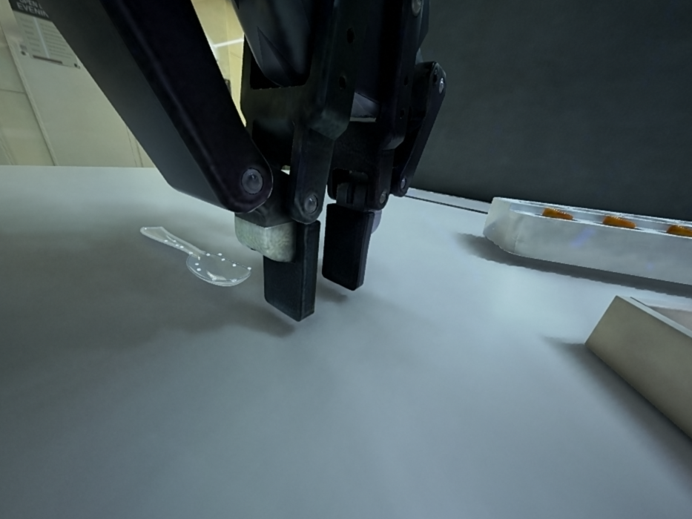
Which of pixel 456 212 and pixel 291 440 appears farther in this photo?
pixel 456 212

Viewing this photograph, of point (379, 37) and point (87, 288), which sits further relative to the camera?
point (87, 288)

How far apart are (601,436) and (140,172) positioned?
0.548 metres

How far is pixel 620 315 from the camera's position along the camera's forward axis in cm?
9.3

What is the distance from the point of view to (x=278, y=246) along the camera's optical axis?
7.1 cm

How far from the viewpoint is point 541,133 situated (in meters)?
0.452

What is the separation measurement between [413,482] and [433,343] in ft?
0.167

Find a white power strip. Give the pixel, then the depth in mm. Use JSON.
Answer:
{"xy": [686, 263], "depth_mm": 161}

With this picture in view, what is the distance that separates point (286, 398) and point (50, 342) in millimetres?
82

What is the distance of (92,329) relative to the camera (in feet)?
0.286

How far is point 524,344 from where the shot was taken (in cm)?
10.3

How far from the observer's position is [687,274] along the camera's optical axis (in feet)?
0.537

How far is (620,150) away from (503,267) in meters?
0.455

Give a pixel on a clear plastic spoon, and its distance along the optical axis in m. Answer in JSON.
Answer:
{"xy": [219, 275], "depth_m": 0.127}

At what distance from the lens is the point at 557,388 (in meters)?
0.083

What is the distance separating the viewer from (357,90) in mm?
72

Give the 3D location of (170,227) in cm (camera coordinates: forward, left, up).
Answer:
(18.6, 13.4, 2.5)

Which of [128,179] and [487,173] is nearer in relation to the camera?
[128,179]

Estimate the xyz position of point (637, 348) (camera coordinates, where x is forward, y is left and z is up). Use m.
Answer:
(0.086, -0.111, -0.034)
